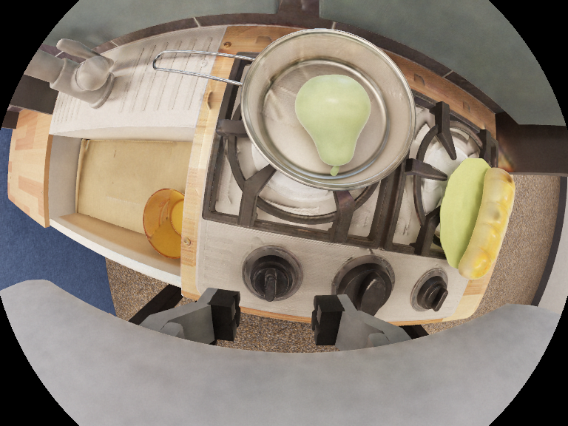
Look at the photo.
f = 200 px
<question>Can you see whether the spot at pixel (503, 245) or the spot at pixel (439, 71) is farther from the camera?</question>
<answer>Ranking the spot at pixel (503, 245) and the spot at pixel (439, 71) by depth, the farther comes out as the spot at pixel (503, 245).</answer>
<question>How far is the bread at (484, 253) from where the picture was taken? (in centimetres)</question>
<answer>The bread at (484, 253) sits 10.1 centimeters from the camera.</answer>
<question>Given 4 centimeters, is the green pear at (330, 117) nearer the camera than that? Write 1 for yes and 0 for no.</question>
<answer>0</answer>
